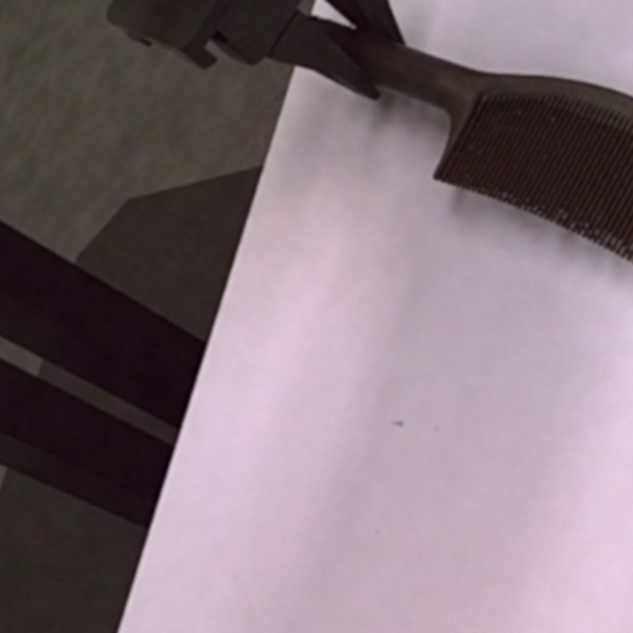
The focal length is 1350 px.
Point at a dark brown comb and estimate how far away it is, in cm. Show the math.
Location: (594, 160)
Edge pixels: (463, 189), (513, 73)
Size in pixels = sqrt((513 - 463)**2 + (189 - 73)**2) = 126 px
Real size ~ 4.6 cm
Distance from the camera = focal length * real size / size in pixels = 1350 * 4.6 / 126 = 49.3 cm
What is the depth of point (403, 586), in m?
0.459
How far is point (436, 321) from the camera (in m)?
0.503
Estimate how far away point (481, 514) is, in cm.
45.2
